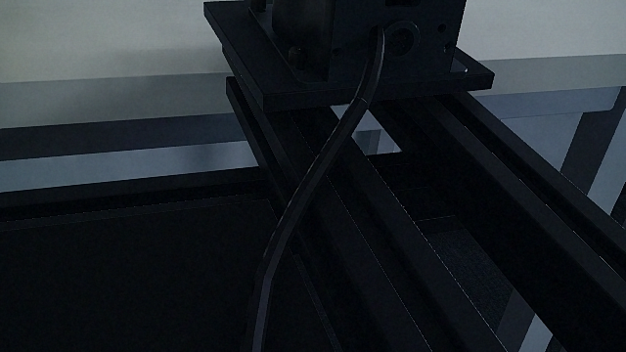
[INFO] proximity winner the black cable seen at (x=255, y=301) vs pixel (x=161, y=180): the black cable seen at (x=255, y=301)
[INFO] pixel (x=406, y=192)-pixel (x=611, y=260) closer to camera: pixel (x=611, y=260)
[INFO] pixel (x=306, y=164) depth (from camera): 22 cm
[INFO] more remote of pixel (x=419, y=308) and pixel (x=350, y=68): pixel (x=350, y=68)
[INFO] viewer distance to pixel (x=268, y=249): 18 cm
[INFO] pixel (x=406, y=192) distance from the black cable seen at (x=255, y=301): 12 cm
[INFO] pixel (x=611, y=260) to pixel (x=306, y=164) dist: 11 cm
